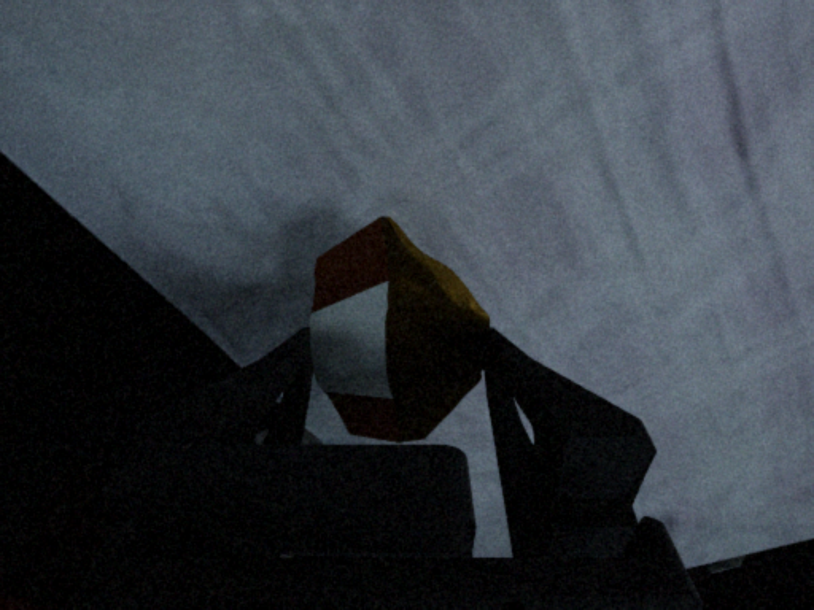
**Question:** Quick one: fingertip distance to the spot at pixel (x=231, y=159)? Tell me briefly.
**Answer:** 11.3 cm, roughly.

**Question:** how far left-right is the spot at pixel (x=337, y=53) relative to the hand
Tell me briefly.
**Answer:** 2.4 cm left, approximately.

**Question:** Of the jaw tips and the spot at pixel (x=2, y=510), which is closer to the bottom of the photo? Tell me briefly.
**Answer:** The spot at pixel (x=2, y=510) is closer to the bottom edge than the jaw tips.

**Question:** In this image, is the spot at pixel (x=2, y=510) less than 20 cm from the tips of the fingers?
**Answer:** no

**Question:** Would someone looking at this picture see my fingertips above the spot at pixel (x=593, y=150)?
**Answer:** No.

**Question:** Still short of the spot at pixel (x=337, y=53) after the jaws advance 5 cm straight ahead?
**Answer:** yes

